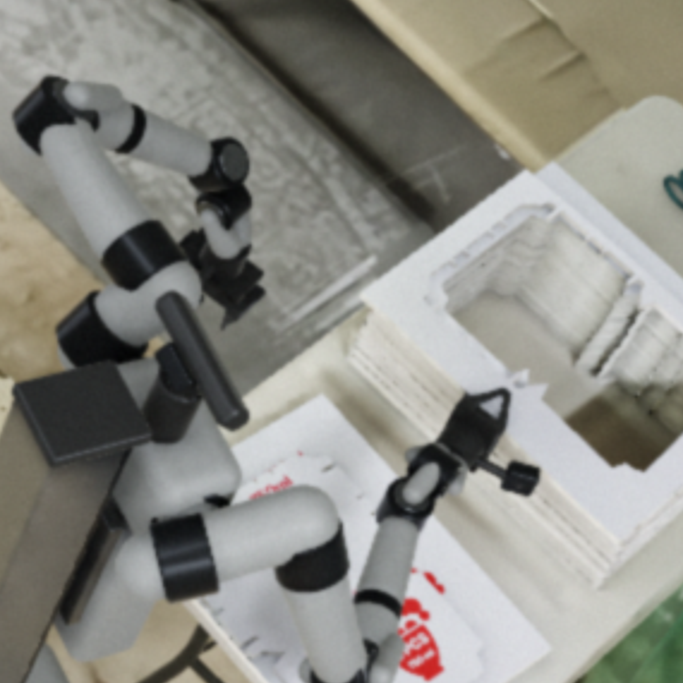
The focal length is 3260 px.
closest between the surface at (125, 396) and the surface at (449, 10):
surface at (125, 396)
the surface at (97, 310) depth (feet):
12.5
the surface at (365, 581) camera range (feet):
13.1
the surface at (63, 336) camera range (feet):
12.5
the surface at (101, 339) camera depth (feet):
12.4
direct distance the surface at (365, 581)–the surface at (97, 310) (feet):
1.6
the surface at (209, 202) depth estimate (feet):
13.5
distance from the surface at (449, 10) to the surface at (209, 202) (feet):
4.4
